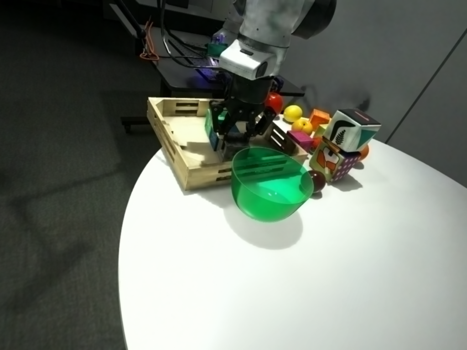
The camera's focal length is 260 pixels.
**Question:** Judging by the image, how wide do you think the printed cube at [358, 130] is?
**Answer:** 4.1 inches

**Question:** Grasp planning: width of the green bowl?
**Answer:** 5.9 inches

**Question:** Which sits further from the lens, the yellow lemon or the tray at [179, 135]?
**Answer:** the yellow lemon

